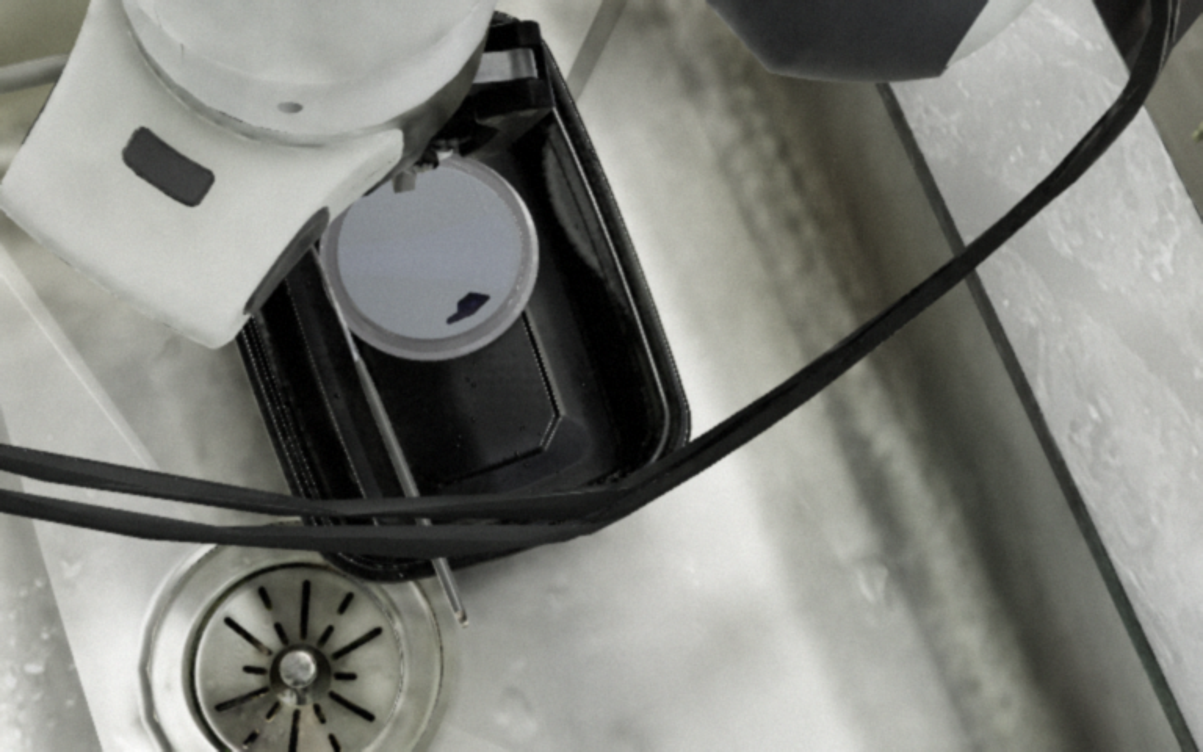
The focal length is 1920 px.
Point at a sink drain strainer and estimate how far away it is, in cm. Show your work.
Position in the image: (309, 685)
Endpoints: (194, 659), (402, 659)
Apparent size = 402 - 194 = 208 px
Actual size ≈ 8.3 cm
Depth = focal length × actual size / apparent size = 1920 × 8.3 / 208 = 76.6 cm
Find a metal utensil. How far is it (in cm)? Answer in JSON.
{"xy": [378, 412], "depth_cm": 74.0}
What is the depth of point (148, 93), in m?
0.441
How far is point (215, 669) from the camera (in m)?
0.767
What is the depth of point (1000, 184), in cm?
68.1
